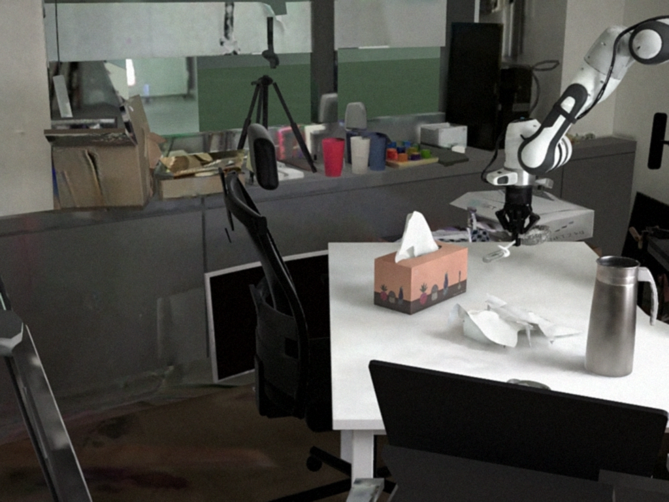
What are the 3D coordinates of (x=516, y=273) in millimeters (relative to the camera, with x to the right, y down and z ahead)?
(503, 62, 2491)

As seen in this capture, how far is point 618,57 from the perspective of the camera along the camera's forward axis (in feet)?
7.311

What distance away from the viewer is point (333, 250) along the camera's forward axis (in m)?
2.709

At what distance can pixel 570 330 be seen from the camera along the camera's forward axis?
6.726ft

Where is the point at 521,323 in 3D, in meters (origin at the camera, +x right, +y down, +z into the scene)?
(0.436, 0.169, 2.104)

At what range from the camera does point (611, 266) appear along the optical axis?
6.049 feet

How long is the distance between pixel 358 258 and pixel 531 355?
0.808 meters

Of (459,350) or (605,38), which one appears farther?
(605,38)

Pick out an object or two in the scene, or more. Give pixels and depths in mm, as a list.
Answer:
- silver metal jug (611, 355): 1808 mm
- white crumpled paper tissue (480, 322): 1976 mm
- orange tissue box (394, 279): 2181 mm

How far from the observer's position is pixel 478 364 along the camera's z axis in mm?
1888

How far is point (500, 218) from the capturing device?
8.396 ft

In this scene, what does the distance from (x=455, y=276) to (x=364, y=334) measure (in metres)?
0.354

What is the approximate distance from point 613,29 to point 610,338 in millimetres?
855

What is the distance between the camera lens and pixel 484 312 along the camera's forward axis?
2010mm

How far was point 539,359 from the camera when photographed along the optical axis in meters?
1.915

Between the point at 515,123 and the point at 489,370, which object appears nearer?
the point at 489,370

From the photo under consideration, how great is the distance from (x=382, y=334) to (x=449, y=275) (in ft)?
1.016

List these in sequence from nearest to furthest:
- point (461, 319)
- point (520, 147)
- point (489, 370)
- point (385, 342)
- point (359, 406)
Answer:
point (359, 406) → point (489, 370) → point (385, 342) → point (461, 319) → point (520, 147)
